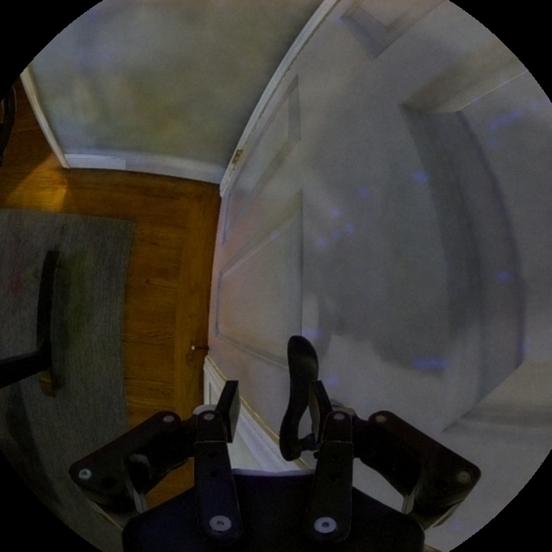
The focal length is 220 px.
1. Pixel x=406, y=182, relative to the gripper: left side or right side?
Right
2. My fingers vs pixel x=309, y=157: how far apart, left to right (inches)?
Right 2 inches
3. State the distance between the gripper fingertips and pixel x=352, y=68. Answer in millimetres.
366 millimetres
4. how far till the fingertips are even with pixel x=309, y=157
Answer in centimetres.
16 centimetres
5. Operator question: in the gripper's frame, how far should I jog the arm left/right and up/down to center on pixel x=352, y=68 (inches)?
Right 4 inches and up 14 inches
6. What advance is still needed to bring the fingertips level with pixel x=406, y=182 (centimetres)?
1 centimetre
